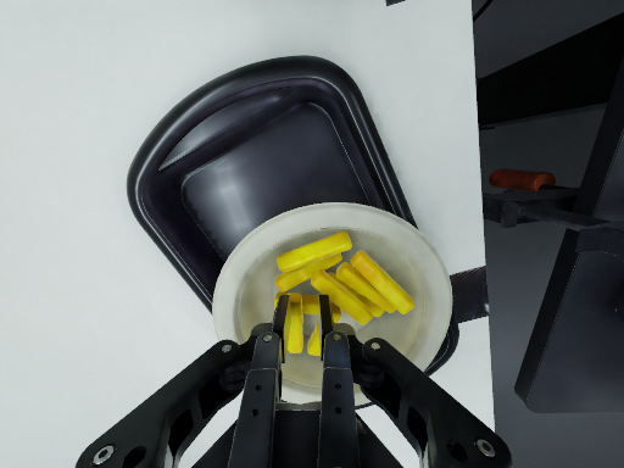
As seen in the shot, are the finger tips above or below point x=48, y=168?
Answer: below
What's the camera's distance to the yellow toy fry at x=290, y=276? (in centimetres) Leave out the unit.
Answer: 17.3
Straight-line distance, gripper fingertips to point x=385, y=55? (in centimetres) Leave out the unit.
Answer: 17.0
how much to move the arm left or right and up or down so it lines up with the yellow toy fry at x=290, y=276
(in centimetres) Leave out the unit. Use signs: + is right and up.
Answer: -1.1, 1.5
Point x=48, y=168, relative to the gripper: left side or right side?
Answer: left
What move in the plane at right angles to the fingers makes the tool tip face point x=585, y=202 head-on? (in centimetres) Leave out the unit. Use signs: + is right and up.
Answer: 19.9, 6.7
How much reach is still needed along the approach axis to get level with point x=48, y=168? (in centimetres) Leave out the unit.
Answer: 3.0
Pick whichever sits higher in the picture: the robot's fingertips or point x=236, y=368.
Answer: the robot's fingertips
